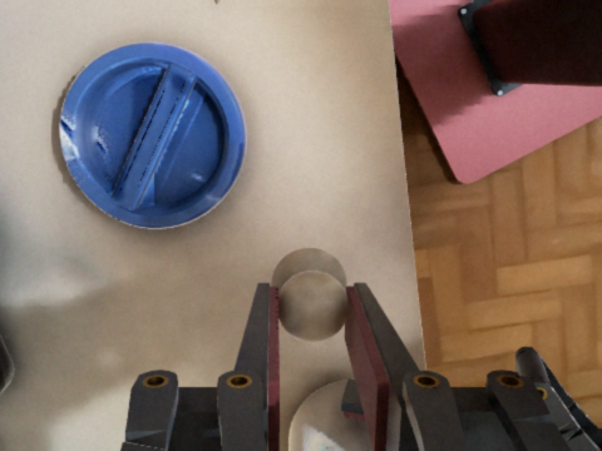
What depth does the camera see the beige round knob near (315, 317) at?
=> 20.2 centimeters
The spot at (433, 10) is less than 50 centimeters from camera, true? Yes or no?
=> no
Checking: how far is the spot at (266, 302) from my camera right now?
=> 19.6 centimeters
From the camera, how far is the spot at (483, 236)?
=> 132.1 centimeters
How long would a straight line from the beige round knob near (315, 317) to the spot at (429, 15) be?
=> 108.8 centimeters
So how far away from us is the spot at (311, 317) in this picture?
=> 20.2 centimeters
